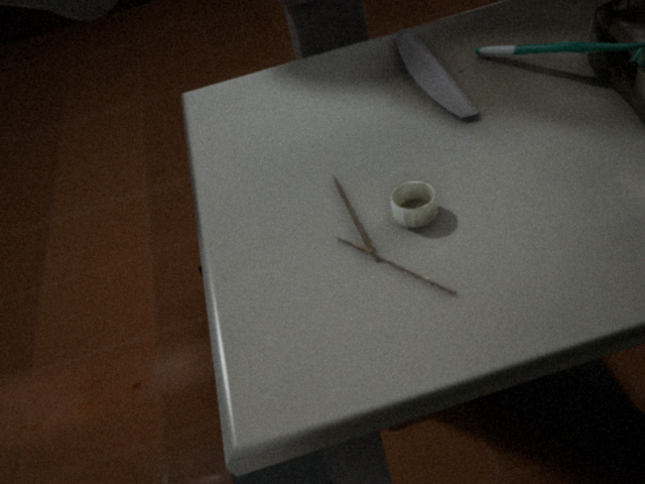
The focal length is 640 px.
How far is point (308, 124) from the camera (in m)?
0.567
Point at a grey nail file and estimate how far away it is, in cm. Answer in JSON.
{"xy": [452, 103], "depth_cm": 53.9}
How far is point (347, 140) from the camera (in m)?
0.537
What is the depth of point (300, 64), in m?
0.654
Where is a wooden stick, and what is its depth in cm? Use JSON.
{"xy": [362, 233], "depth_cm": 44.0}
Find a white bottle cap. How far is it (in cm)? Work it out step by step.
Position in the image: (422, 201)
Edge pixels: (391, 206), (436, 202)
Size in the image = √((436 - 391)² + (206 - 202)²) = 45 px
Actual size ≈ 3.1 cm
Depth = focal length · actual size / size in the image = 640 · 3.1 / 45 = 44.1 cm
